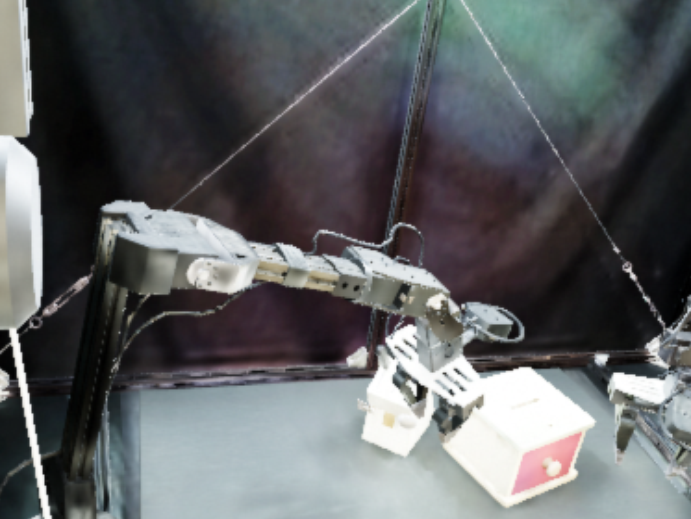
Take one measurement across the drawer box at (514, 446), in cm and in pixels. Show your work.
True span ≈ 18.4 cm
Edges: (483, 486), (559, 391)
Span in pixels = √((559 − 483)² + (486 − 391)²) = 122 px
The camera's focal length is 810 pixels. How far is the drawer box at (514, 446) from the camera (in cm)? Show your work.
Distance = focal length × true span / span in pixels = 810 × 18.4 / 122 = 122.2 cm
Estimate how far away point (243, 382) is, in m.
1.297
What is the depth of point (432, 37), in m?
1.103
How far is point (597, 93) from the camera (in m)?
1.247
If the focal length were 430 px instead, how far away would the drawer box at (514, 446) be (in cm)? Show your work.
Distance = focal length × true span / span in pixels = 430 × 18.4 / 122 = 64.9 cm
